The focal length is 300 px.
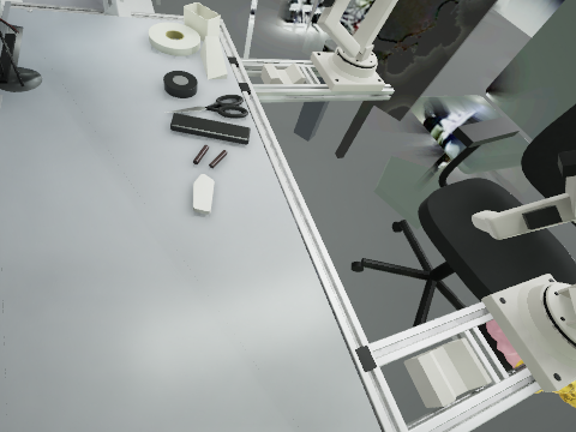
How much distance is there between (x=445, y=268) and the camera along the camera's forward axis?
1261mm

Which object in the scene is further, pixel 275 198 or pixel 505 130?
pixel 505 130

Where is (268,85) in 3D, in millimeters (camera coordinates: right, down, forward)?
(-49, -300, 697)

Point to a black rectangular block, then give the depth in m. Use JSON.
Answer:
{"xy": [180, 121], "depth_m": 0.537}

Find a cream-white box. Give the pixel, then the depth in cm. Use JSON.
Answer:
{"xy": [192, 16], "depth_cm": 69.7}

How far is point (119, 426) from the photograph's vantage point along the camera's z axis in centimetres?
29.8

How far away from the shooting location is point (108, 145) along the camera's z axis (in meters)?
0.484

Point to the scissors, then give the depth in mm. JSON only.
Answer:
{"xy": [234, 106], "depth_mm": 608}

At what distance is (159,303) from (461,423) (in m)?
0.417

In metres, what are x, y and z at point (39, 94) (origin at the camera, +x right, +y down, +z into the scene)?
(-0.437, -0.213, 0.506)

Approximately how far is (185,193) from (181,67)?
346mm

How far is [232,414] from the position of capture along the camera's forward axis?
330 millimetres

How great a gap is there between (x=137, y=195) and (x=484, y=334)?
4.332ft

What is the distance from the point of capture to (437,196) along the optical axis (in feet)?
3.602

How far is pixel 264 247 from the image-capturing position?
457 mm

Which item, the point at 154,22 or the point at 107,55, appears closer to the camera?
the point at 107,55

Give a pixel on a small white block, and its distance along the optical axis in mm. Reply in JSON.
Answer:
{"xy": [202, 204], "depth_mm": 457}

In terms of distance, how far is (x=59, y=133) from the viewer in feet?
1.548

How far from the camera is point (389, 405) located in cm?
38.1

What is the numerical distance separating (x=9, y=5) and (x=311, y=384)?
0.944 metres

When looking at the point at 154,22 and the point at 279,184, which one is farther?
the point at 154,22
